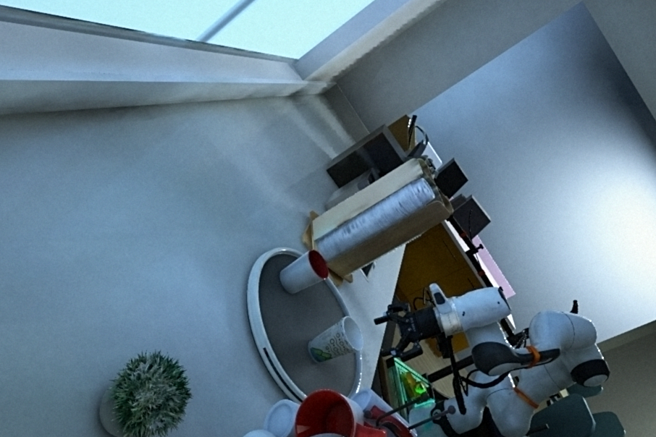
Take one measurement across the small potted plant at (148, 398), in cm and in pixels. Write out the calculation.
True size ≈ 11.7 cm
Opposite edges: (111, 384), (185, 413)
Apparent size = √((185 − 111)² + (413 − 384)²) = 79 px
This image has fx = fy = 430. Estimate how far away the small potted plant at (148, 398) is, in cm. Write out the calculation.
Depth = focal length × true size ÷ apparent size = 430 × 11.7 ÷ 79 = 63.7 cm
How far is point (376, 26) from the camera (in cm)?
200.6
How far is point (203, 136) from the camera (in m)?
1.27
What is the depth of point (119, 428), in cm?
59.7
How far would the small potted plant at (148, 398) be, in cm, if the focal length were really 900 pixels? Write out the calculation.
Depth = focal length × true size ÷ apparent size = 900 × 11.7 ÷ 79 = 133.3 cm
